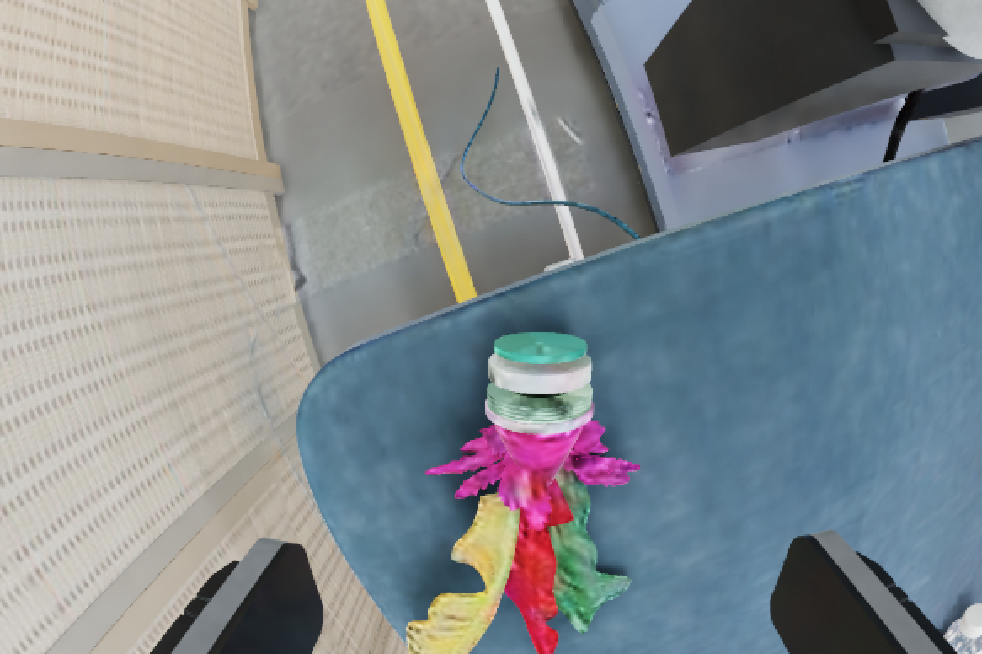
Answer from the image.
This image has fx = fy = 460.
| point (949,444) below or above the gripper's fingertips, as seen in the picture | above |
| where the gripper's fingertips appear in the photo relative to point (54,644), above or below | above |
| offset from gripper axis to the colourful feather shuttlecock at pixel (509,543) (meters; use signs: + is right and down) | (-0.012, 0.071) |
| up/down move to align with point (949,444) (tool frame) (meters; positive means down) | 0.065 |
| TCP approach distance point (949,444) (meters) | 0.125 |
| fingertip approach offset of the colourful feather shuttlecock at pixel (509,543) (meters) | 0.095 |
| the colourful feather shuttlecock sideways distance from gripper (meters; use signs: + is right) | -0.012 |
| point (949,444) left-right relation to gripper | right |
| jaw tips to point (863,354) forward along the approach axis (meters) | 0.125 |
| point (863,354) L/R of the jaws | right |
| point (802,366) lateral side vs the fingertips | right |
